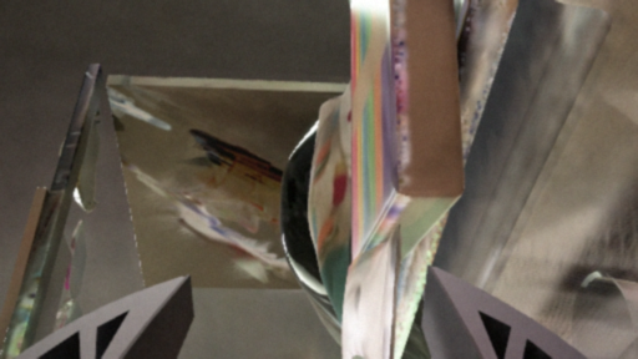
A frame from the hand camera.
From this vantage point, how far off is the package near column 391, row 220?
About 19.9 centimeters

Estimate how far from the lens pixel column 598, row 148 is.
About 21.3 centimeters

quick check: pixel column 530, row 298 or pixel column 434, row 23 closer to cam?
Pixel column 434, row 23

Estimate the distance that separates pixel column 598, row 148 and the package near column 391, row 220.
About 6.9 centimeters

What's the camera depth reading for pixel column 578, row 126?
About 20.5 centimeters

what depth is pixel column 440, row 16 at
About 18.9 centimeters

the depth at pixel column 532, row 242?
About 25.1 centimeters

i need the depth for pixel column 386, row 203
About 19.0 centimeters

